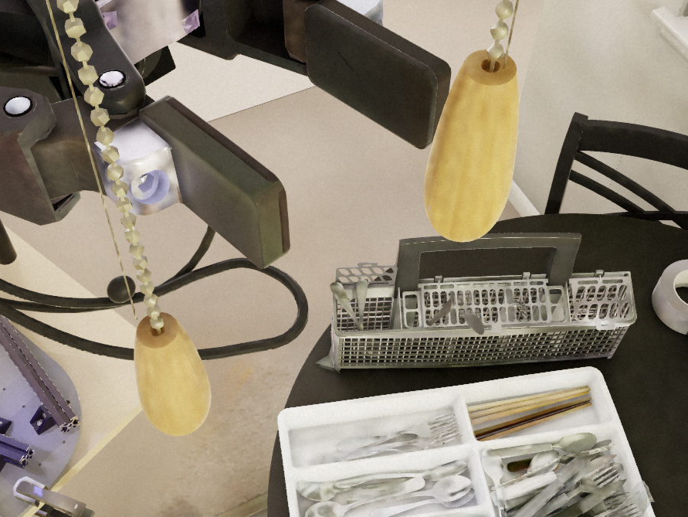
Input: Work out whether the point at (663,59) or the grey spoon seen at (570,443) is the more distant one. Answer in a sentence.
Output: The more distant is the point at (663,59).
Input: Find the distance between the fork seen at (421,428) and the camera. Tell me briefly.
Output: 137cm.
Input: How far off is the grey dishwasher cutlery basket seen at (557,309) from the fork seen at (421,428)? Tell me briefly.
Output: Roughly 28cm.
Input: what's the gap in depth from the point at (162,141) to the point at (443,403)
Tell me briefly.
Output: Estimated 121cm.
Input: What's the depth to the grey dishwasher cutlery basket seen at (557,309)? Tell me briefly.
Output: Somewhere near 141cm.
